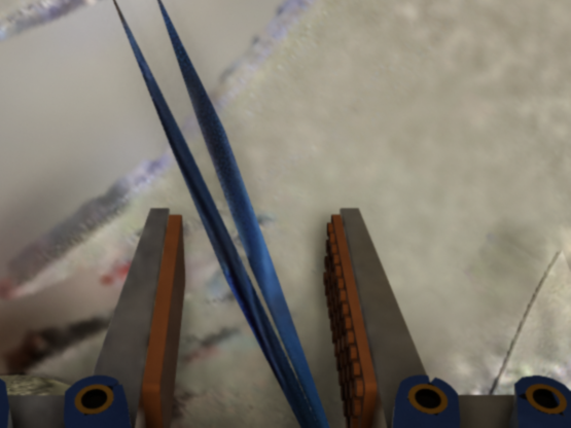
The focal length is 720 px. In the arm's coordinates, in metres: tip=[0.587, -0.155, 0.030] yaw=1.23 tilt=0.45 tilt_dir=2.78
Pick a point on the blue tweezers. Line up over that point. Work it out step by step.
Blue tweezers: pixel (229, 263)
Spot straight below the gripper: (252, 235)
Error right in the image ≈ -0.006 m
Error up in the image ≈ -0.007 m
Image right, in the arm's axes = (cos(yaw), sin(yaw)) = (cos(1.23), sin(1.23)) = (0.334, 0.942)
Image up, in the arm's axes = (-sin(yaw), cos(yaw)) = (-0.942, 0.334)
Move = error right × image right + error up × image up = -0.006 × (0.334, 0.942) + (-0.007) × (-0.942, 0.334) = (0.005, -0.008) m
Target = tip + move = (0.587, -0.155) + (0.005, -0.008) = (0.592, -0.163) m
Distance to move = √(0.005² + (-0.008)²) = 0.009 m
Already lined up (within 0.02 m)? 0.009 < 0.02, so yes
